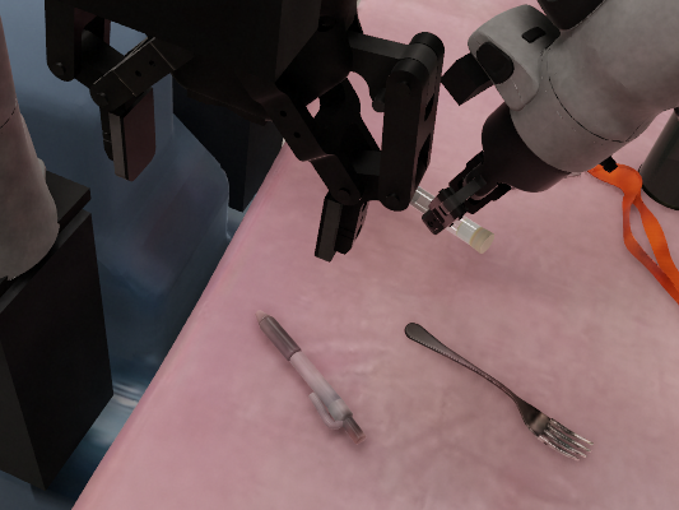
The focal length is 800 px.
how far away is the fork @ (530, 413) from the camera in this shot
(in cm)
The depth is 67.2 centimeters.
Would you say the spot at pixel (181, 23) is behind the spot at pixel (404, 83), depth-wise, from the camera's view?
Nope
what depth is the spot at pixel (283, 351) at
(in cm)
Somewhere near 67.1 centimeters.
